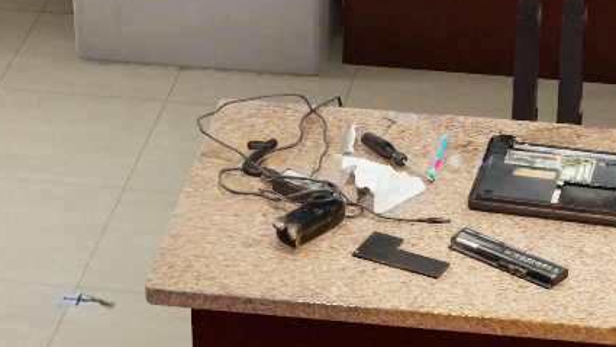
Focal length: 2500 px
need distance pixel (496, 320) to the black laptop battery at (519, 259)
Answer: 0.5 feet
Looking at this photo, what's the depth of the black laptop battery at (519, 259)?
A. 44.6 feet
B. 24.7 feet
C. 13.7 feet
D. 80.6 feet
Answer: C
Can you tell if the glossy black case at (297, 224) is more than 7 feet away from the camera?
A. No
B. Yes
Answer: B
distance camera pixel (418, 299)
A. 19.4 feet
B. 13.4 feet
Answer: B
